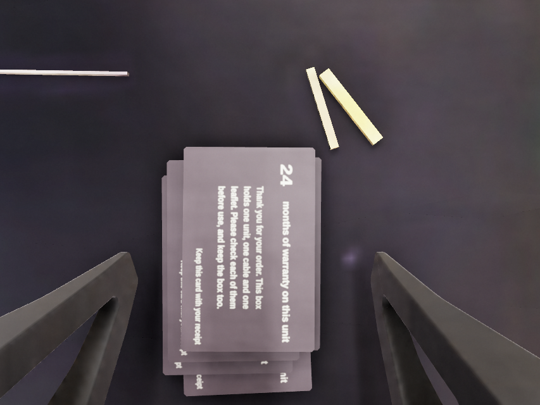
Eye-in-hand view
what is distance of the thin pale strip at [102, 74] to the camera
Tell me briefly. 0.160 metres from the camera.
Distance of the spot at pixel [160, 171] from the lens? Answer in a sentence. I'd estimate 0.160 metres.
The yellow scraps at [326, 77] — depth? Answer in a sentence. The depth is 0.156 metres.
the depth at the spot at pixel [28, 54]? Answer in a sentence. It's 0.164 metres away.
